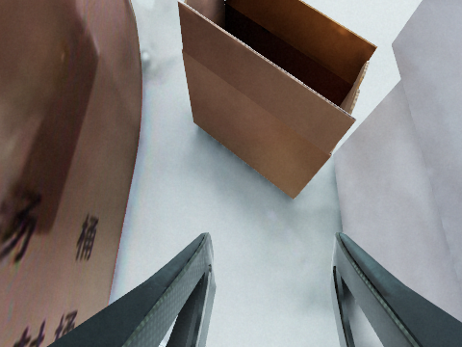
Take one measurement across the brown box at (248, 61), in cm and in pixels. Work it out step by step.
Actual span ≈ 19.9 cm
Edges: (179, 12), (347, 131)
Span in pixels = sqrt((347 - 179)^2 + (131 - 12)^2) = 206 px
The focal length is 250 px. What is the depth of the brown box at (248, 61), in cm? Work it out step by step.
Distance = focal length * actual span / span in pixels = 250 * 19.9 / 206 = 24.2 cm
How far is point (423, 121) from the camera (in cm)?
18.0
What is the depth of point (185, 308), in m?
0.09
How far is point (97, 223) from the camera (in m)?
0.28
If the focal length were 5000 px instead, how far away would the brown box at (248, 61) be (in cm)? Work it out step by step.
Distance = focal length * actual span / span in pixels = 5000 * 19.9 / 206 = 483.0 cm
